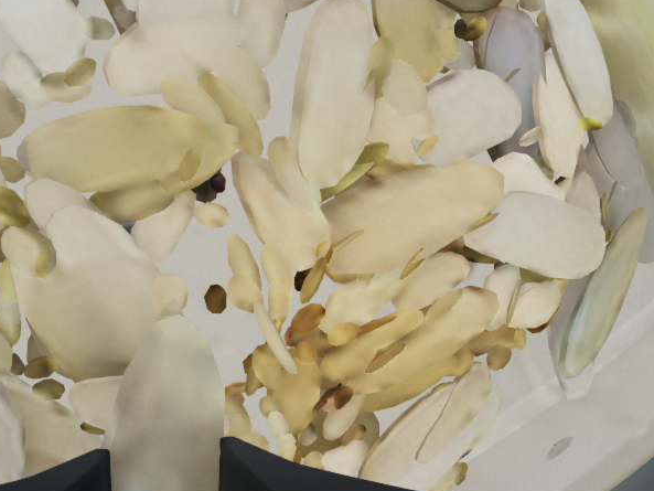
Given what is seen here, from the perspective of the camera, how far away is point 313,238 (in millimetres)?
136

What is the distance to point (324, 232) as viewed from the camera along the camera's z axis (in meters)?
0.136

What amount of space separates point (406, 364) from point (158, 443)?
2.26 inches

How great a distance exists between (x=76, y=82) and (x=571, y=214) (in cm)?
11.4

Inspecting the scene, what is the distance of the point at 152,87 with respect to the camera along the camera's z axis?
134 millimetres

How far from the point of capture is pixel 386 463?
0.512ft

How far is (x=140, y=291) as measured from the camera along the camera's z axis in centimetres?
13.9

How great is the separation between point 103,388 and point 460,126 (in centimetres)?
9.5

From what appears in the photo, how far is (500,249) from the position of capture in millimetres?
146

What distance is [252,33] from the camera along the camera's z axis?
5.63 inches

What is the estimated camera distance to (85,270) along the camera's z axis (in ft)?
0.448

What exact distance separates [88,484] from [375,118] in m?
0.093

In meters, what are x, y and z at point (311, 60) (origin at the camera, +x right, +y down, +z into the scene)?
(-0.003, -0.038, 0.138)

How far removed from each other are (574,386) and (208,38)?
13.6 centimetres

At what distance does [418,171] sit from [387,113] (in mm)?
14

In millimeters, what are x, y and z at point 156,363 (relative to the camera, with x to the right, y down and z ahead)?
(-27, 19, 106)

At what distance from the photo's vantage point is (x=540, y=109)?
15.3cm

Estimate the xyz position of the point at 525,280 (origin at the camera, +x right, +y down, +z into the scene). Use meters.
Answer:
(0.046, 0.008, 0.155)
